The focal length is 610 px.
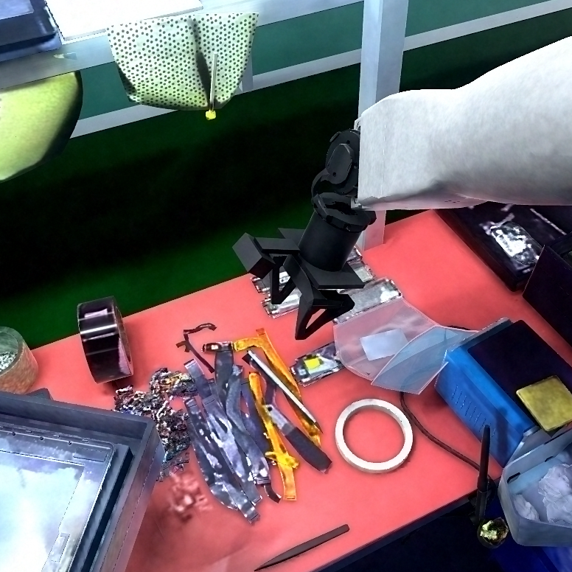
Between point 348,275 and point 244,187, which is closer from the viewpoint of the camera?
point 348,275

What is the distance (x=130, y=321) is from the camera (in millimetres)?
939

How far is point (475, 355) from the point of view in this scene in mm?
771

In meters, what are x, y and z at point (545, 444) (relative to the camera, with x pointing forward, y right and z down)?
(0.741, 0.315, 0.193)

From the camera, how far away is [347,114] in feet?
4.225

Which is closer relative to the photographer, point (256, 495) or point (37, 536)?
point (37, 536)

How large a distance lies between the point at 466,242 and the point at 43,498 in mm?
748

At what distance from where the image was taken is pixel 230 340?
36.03 inches

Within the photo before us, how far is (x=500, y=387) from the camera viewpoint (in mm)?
743

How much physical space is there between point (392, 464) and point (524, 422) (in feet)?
0.559

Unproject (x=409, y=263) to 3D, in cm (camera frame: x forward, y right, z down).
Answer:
(101.1, 20.5, -3.8)

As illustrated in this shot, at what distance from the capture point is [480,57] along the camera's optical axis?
4.698ft

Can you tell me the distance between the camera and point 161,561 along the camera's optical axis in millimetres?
716

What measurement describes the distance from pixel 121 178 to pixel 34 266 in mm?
248

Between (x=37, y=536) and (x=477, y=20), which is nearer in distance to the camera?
(x=37, y=536)

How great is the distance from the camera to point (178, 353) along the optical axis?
0.901 meters

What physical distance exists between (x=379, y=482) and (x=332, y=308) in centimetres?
25.2

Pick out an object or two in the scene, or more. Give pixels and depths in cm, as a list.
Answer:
- dark strip [201,456]: 79.4 cm
- small board [304,366]: 87.9 cm
